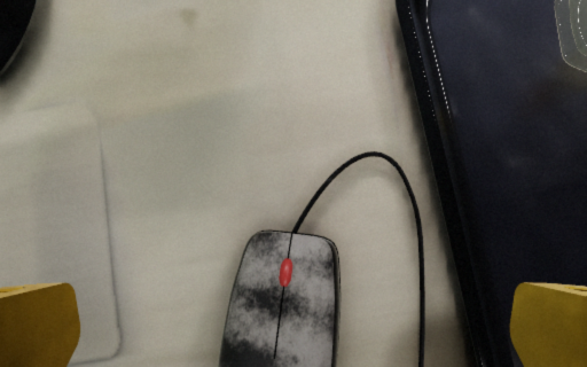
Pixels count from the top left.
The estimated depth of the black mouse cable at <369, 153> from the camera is 20.3 cm.
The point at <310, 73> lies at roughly 22.2 cm from the camera.
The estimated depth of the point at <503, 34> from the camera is 21.2 cm.
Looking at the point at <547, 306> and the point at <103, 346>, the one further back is the point at <103, 346>.
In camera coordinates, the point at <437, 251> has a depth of 20.2 cm.
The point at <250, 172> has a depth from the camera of 21.7 cm.
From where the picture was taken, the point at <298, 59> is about 22.4 cm away.
